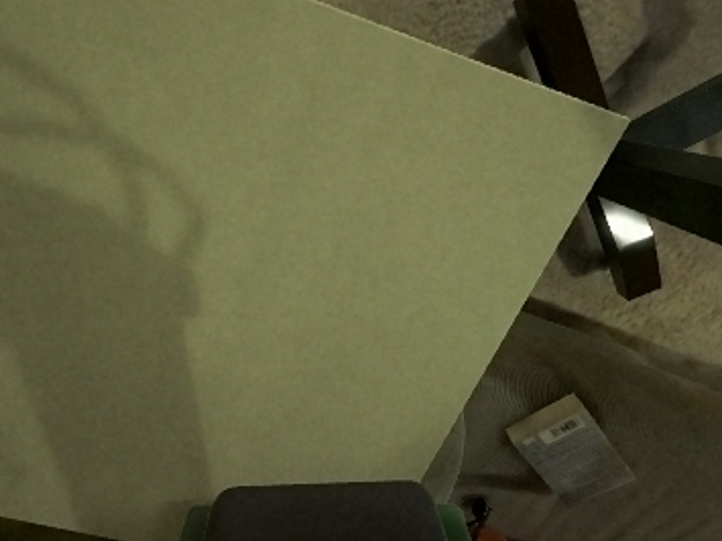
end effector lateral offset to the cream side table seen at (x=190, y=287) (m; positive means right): -0.05
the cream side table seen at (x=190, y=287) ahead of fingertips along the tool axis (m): 0.07
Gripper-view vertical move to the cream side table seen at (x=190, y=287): up
